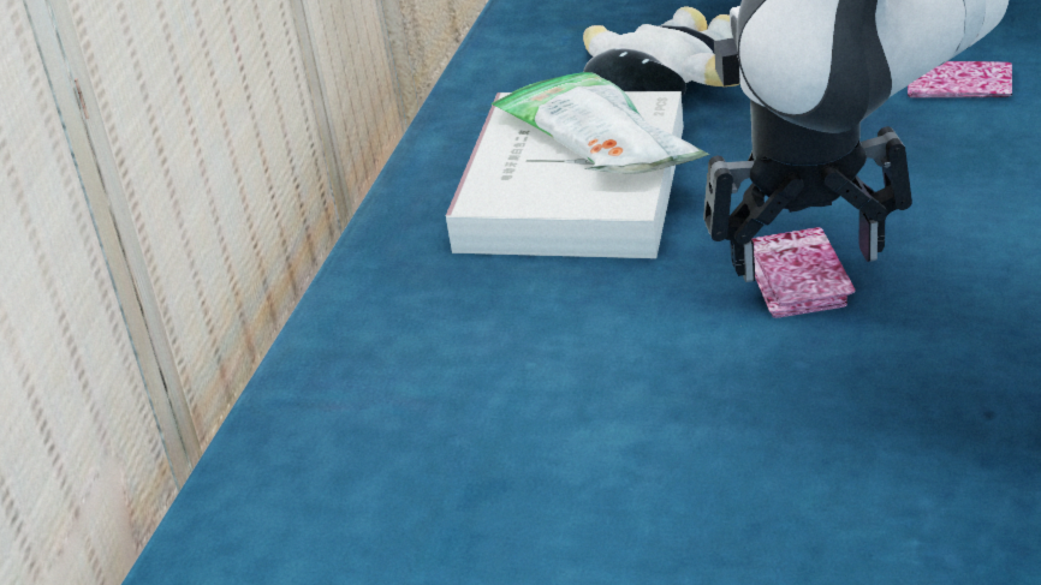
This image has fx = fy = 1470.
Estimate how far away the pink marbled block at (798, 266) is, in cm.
114.1
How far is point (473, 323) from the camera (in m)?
1.15
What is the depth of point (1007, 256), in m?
1.12
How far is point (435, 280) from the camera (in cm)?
120.7
